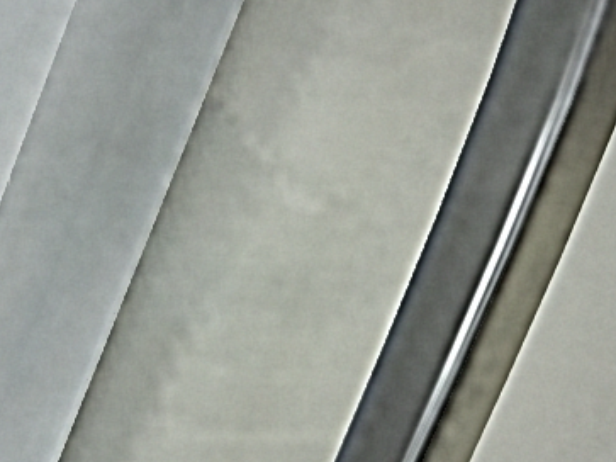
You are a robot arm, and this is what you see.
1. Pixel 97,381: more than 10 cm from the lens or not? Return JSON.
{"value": true}
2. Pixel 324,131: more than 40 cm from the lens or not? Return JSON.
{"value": false}
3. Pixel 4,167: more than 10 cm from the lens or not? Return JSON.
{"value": true}
